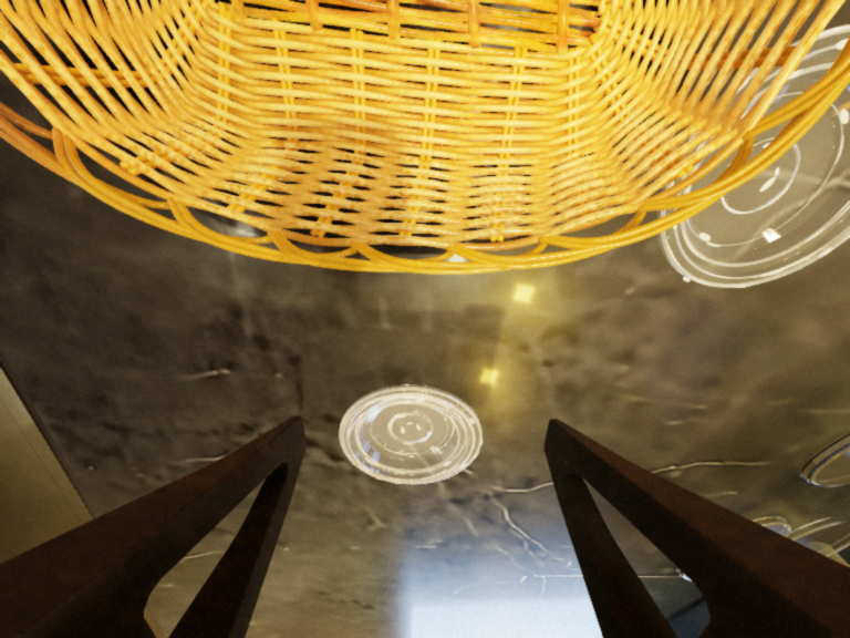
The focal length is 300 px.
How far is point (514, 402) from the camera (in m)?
0.197
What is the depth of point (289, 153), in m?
0.116
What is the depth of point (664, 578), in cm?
32.6
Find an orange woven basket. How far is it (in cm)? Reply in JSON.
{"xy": [549, 137], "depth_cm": 11.8}
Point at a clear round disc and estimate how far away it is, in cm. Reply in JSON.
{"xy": [394, 442], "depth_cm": 21.1}
